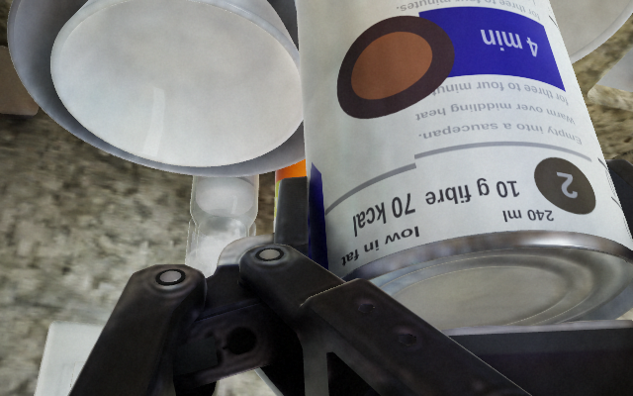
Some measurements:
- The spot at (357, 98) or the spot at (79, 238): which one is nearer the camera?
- That would be the spot at (357, 98).
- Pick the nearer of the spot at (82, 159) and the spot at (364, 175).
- The spot at (364, 175) is closer to the camera.
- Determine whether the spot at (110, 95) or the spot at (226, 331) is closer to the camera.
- That would be the spot at (226, 331).
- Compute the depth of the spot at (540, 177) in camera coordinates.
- It's 0.121 metres away.
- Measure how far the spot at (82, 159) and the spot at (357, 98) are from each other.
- I'd say 0.320 metres.
